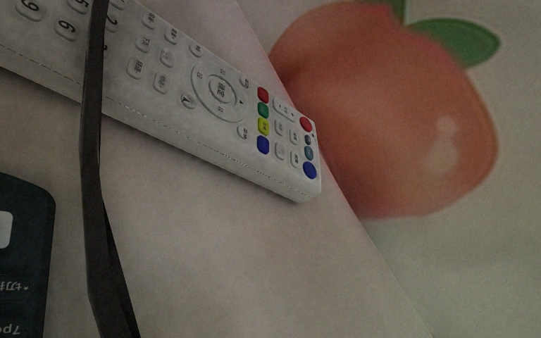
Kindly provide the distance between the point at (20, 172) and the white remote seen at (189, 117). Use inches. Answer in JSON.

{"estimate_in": 2.2}

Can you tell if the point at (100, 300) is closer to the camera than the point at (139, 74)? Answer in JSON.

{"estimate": true}

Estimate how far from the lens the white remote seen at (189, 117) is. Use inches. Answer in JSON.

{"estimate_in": 5.5}

